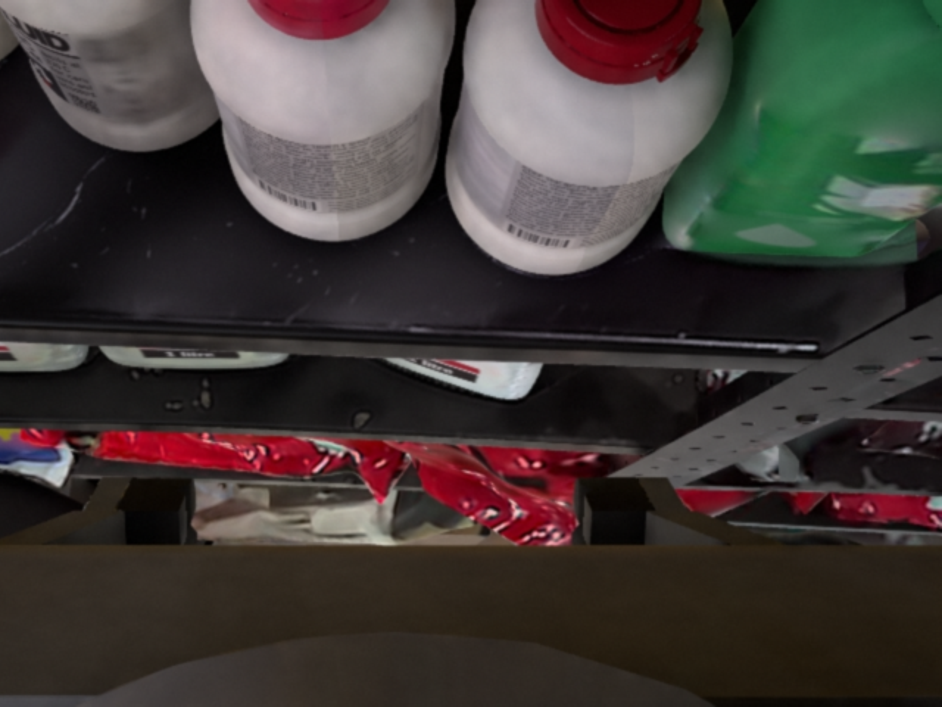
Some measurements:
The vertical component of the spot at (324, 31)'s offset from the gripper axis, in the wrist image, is 7.2 cm up.
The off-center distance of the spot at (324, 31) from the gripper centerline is 1.5 cm to the left.
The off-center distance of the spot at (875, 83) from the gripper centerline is 12.7 cm to the right.
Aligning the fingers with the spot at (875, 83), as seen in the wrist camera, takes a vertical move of 6.0 cm up.
